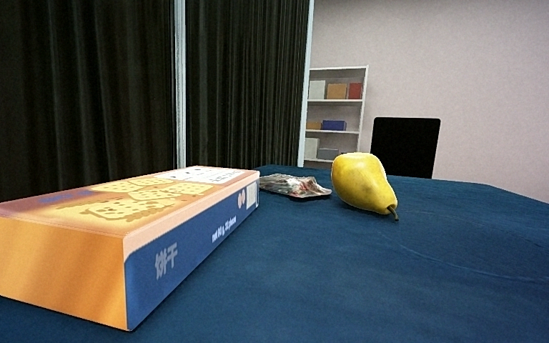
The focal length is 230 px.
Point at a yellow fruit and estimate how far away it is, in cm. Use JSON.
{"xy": [372, 186], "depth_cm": 27.9}
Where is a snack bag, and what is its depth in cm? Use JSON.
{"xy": [296, 185], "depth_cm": 35.5}
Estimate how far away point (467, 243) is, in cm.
21.9
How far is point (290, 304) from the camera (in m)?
0.126
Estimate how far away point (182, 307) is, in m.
0.119
